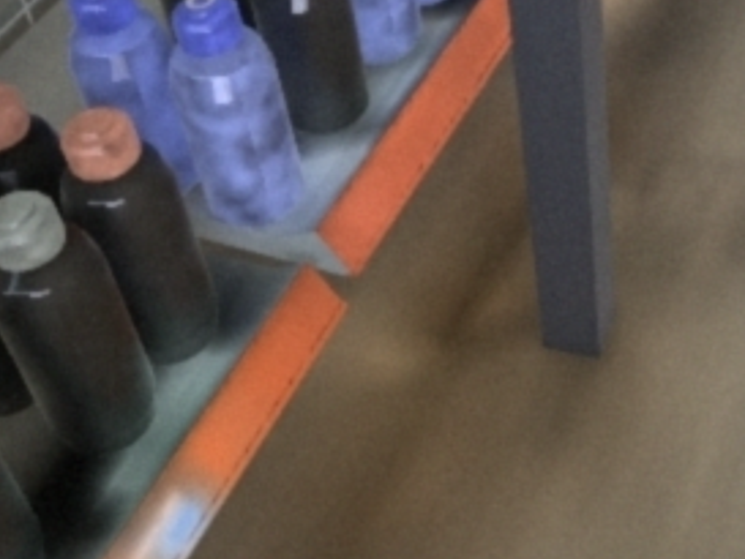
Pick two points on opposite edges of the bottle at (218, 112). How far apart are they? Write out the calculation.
Physical size ≈ 6.3 cm
Endpoints: (183, 124), (281, 92)
Size in the image = √((281 - 183)² + (124 - 92)²) = 103 px
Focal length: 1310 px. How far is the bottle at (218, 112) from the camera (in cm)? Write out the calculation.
Depth = focal length · physical size / size in the image = 1310 · 6.3 / 103 = 80.1 cm
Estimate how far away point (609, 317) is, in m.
0.93
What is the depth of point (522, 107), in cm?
78.8
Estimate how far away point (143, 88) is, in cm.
82.3
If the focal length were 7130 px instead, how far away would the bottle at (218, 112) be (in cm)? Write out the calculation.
Depth = focal length · physical size / size in the image = 7130 · 6.3 / 103 = 436.1 cm
